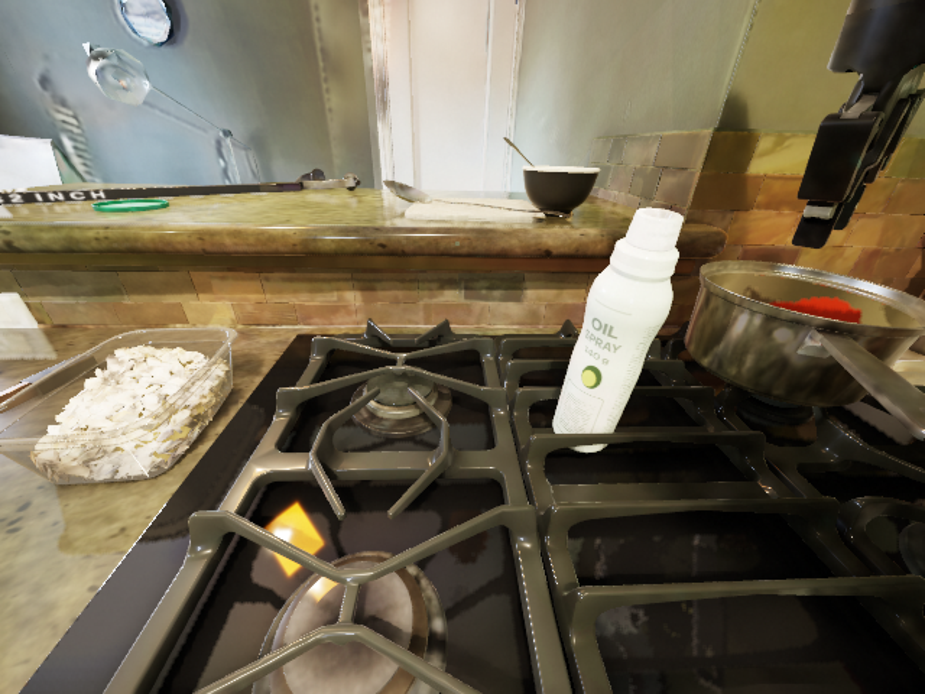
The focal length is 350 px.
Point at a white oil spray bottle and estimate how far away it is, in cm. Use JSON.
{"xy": [629, 282], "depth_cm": 21.8}
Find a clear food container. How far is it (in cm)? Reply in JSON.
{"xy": [87, 460], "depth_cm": 27.7}
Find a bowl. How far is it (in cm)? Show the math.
Position in the image: (560, 184)
Edges: (525, 190), (592, 190)
Size in pixels = 592 - 525 = 67 px
Physical size ~ 9.7 cm
Depth = focal length * physical size / size in pixels = 350 * 9.7 / 67 = 50.7 cm
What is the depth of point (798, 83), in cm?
44.8
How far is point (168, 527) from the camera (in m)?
0.27
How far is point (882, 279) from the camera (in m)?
0.58
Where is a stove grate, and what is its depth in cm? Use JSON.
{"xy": [146, 662], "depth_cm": 17.5}
